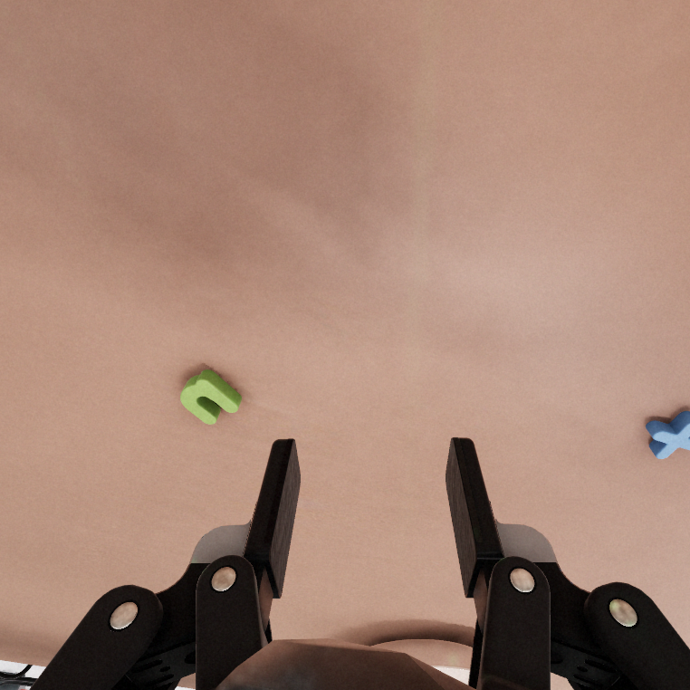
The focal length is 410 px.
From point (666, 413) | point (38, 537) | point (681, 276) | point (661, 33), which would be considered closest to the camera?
point (661, 33)

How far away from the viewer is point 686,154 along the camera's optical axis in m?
0.139

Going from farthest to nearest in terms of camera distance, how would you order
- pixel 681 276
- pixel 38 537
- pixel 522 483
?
1. pixel 38 537
2. pixel 522 483
3. pixel 681 276

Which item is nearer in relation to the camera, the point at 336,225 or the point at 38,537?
the point at 336,225

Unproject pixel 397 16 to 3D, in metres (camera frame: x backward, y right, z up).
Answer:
(-0.125, 0.017, 0.100)

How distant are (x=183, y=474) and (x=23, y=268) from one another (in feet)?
0.469

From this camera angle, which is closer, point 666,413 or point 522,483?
point 666,413

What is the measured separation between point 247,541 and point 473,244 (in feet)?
0.437

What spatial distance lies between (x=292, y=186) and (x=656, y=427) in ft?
0.725

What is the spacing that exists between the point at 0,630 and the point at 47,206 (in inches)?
19.01

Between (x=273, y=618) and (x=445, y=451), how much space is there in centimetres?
27.8

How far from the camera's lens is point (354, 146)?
14.7 cm

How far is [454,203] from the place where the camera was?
0.512 feet

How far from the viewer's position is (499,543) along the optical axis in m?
0.093

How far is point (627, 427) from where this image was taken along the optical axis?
0.721 feet

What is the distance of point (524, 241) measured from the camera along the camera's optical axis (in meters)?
0.162

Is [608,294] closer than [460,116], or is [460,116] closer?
[460,116]

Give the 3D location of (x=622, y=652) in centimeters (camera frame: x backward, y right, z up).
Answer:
(-7.2, 5.2, -5.7)

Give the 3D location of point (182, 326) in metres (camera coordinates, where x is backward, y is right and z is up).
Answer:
(-0.198, -0.075, 0.009)

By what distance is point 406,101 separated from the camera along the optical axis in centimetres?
13.8

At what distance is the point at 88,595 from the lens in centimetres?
37.5

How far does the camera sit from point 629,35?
0.402 ft

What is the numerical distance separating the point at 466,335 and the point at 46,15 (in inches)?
7.31
